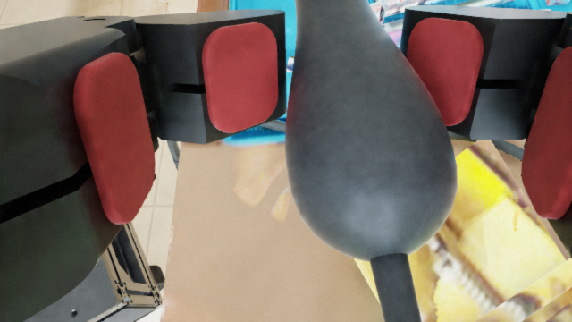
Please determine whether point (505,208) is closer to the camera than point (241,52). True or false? false
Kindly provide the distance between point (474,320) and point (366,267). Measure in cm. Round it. 5 cm
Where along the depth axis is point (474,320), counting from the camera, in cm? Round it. 17 cm
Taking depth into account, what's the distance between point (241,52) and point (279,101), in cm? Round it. 3 cm
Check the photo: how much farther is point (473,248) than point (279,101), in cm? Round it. 5 cm
